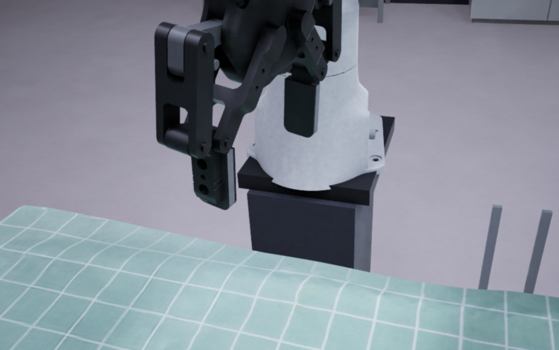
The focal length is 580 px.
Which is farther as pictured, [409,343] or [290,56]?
[409,343]

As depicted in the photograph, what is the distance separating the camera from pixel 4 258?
645mm

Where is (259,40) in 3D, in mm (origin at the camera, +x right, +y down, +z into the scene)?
(-10, -66, 285)

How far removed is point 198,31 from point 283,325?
35.7 cm

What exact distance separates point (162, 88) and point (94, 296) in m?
0.383

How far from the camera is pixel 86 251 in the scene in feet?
2.138

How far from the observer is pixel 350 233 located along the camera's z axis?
723mm

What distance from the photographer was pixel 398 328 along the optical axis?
530mm

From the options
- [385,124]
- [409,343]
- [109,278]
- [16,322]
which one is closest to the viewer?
[409,343]

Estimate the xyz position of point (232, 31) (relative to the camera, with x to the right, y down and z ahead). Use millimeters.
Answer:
(-22, -66, 268)

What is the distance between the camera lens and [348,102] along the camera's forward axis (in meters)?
0.682

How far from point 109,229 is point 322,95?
296 mm

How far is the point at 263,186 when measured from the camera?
0.740 metres

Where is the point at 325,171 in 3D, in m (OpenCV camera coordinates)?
(0.055, -0.004, 0.702)

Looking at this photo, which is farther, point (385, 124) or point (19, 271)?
point (385, 124)

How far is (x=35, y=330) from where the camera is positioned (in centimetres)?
55.0

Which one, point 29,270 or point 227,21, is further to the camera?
point 29,270

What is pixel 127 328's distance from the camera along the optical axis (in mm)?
547

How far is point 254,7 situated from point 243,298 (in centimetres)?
36.0

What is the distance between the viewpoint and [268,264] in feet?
2.032

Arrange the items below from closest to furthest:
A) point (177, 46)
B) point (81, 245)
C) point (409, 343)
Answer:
point (177, 46) < point (409, 343) < point (81, 245)

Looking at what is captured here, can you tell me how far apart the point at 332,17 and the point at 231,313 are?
31.7 cm

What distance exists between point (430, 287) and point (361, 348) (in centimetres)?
11.1
